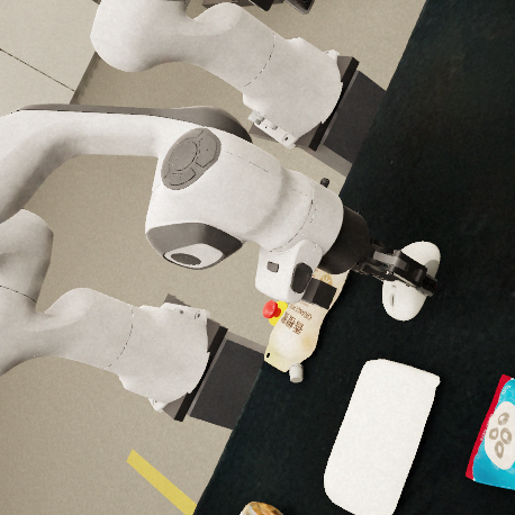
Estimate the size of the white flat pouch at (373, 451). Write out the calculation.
Physical span ≈ 19.3 cm
Edges: (351, 512), (405, 365)
Span in pixels = √((405 - 351)² + (512 - 365)²) = 157 px
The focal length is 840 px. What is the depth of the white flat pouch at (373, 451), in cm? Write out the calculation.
Depth = focal length · physical span / span in pixels = 840 · 19.3 / 157 = 103.3 cm
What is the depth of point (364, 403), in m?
1.088
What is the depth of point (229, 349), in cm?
139.9
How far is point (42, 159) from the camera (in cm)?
87.9
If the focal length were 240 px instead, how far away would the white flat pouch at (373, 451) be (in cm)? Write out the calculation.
Depth = focal length · physical span / span in pixels = 240 · 19.3 / 157 = 29.5 cm
